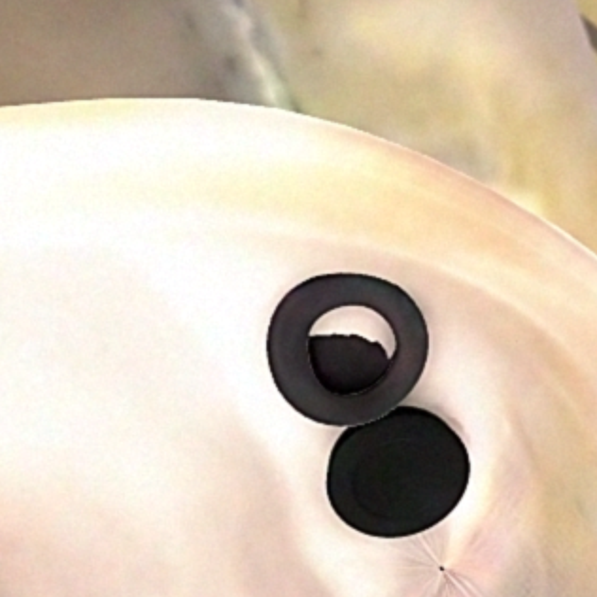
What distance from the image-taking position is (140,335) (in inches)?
13.21

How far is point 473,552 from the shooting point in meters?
0.408

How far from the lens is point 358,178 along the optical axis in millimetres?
189

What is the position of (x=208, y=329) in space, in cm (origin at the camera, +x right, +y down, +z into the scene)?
(-5.2, 1.8, 34.5)

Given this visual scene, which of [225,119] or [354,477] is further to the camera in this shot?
[354,477]

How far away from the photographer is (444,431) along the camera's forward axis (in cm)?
35.6

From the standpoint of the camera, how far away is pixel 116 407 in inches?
12.37

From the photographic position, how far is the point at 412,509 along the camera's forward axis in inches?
14.66

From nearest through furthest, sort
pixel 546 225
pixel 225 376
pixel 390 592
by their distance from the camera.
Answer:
1. pixel 546 225
2. pixel 225 376
3. pixel 390 592

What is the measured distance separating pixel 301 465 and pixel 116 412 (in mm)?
142

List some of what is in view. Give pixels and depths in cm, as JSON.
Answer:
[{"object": "dark round disc", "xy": [412, 469], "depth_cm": 36.5}, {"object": "black ring", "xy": [314, 375], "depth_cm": 34.3}]

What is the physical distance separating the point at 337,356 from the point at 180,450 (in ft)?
0.363

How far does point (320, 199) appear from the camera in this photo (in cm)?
20.2

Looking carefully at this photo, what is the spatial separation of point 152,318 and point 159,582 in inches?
5.75

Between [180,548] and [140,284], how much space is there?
0.494ft

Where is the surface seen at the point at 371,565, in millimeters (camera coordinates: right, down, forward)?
(57, 200, 417)

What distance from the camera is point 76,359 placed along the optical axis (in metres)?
0.309
